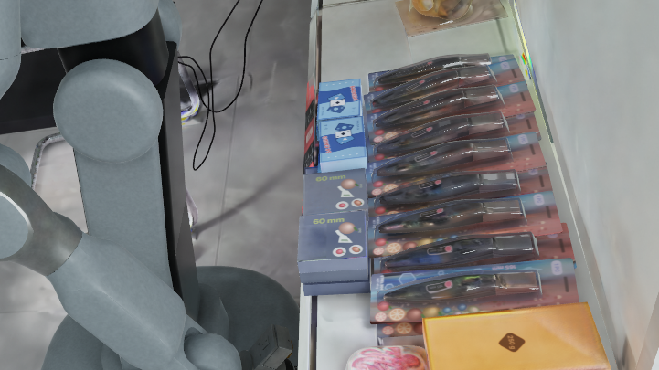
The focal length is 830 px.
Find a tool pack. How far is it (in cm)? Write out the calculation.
Position in the image: (494, 249)
Endpoints: (404, 250), (572, 245)
Size in the image = sqrt((572 - 404)**2 + (250 - 245)**2) = 168 px
Actual size ~ 18.2 cm
Distance from the camera = focal length * actual size / size in the image = 830 * 18.2 / 168 = 89.9 cm
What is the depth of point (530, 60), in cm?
125.2
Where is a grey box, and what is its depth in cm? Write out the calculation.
Position in the image: (348, 195)
Endpoints: (302, 192), (367, 194)
Size in the image = sqrt((367 - 302)**2 + (194 - 192)**2) = 65 px
Actual size ~ 8.2 cm
Distance from the camera = focal length * actual size / size in the image = 830 * 8.2 / 65 = 104.7 cm
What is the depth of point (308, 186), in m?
1.050
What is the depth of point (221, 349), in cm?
105.7
